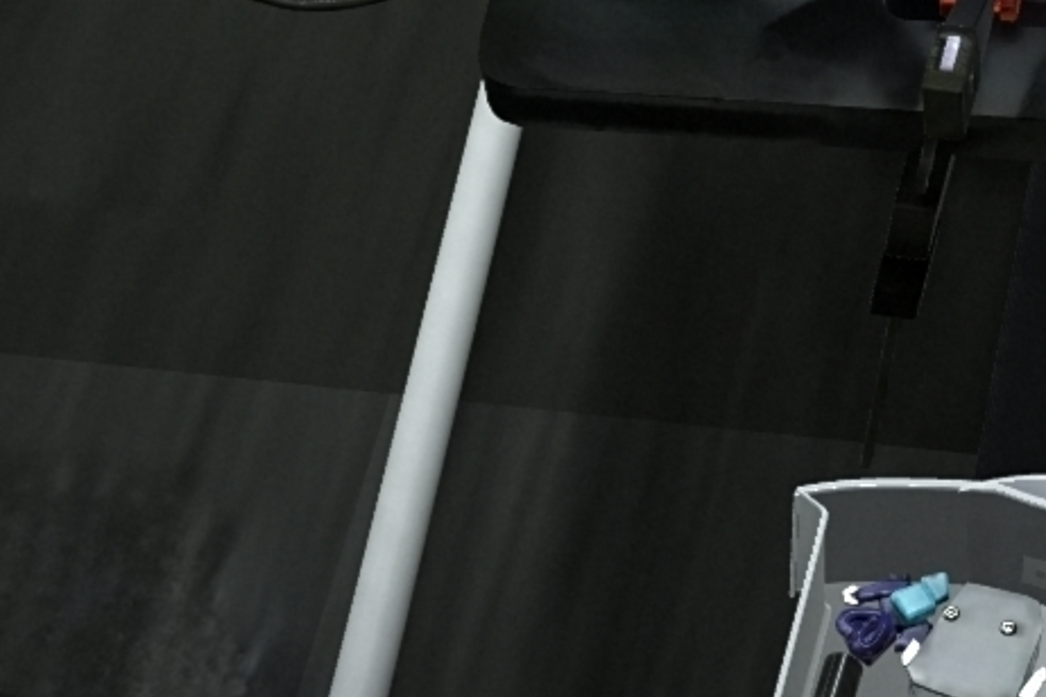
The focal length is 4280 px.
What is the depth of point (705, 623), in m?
2.396
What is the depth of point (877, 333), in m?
2.539
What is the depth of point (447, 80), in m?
2.710
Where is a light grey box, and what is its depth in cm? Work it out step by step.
Position in the image: (961, 657)
Endpoints: (927, 636), (1045, 680)
Size in pixels = √((1045 − 927)² + (680 − 636)²) = 126 px
Actual size ≈ 3.6 cm
Depth = focal length × actual size ÷ size in pixels = 4280 × 3.6 ÷ 126 = 122.3 cm
